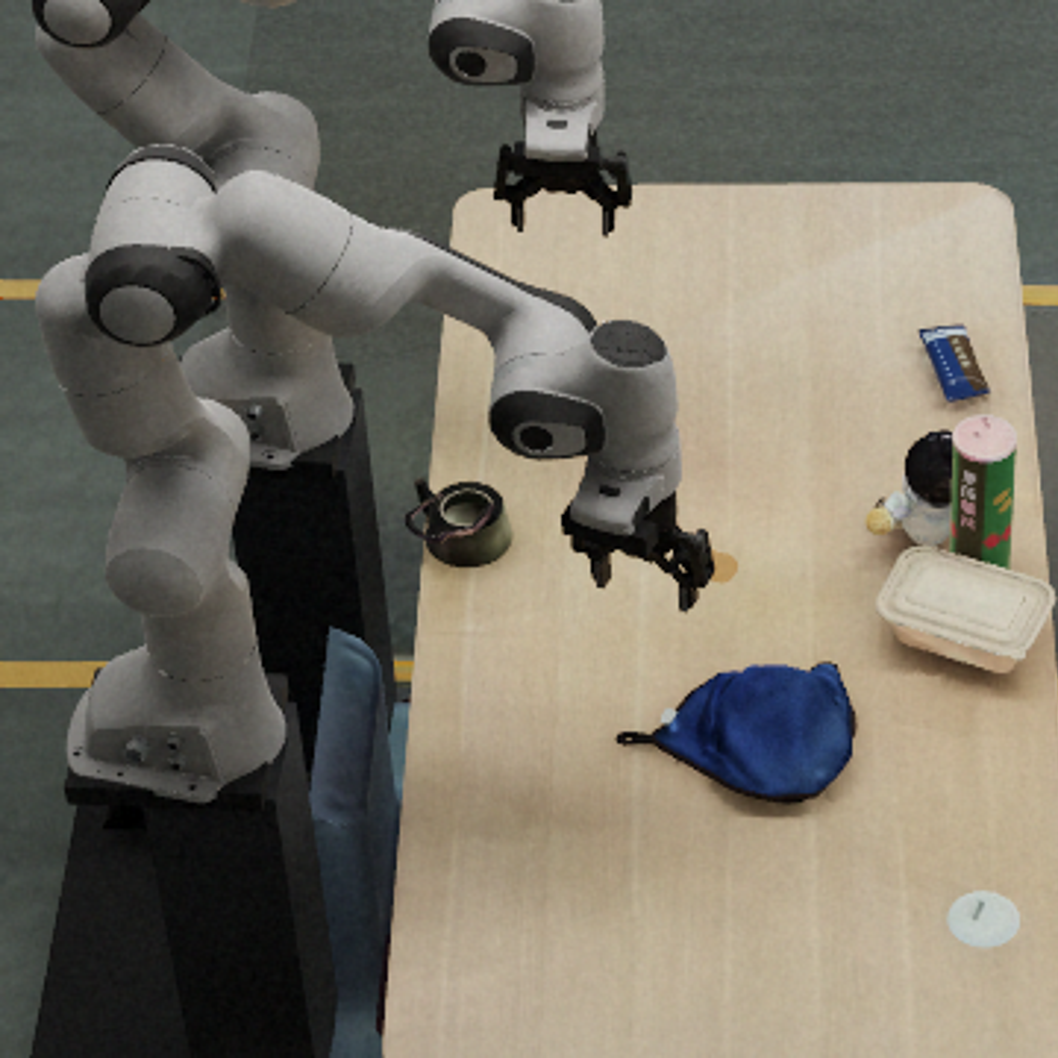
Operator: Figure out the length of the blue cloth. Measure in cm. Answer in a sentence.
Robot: Physically, the blue cloth is about 25 cm in length.
